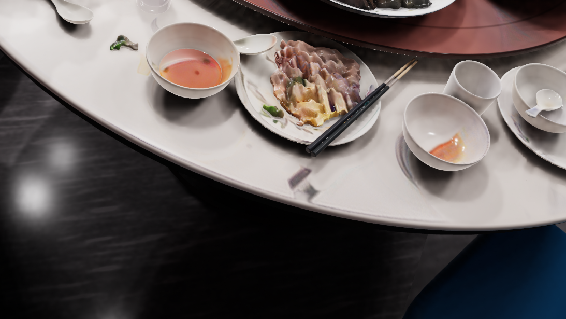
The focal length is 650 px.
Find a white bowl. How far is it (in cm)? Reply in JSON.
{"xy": [464, 134], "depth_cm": 90.5}
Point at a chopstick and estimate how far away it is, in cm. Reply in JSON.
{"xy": [359, 105], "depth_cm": 88.8}
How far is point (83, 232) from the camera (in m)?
1.52
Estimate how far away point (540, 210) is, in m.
0.88
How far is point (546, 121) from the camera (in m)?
0.92
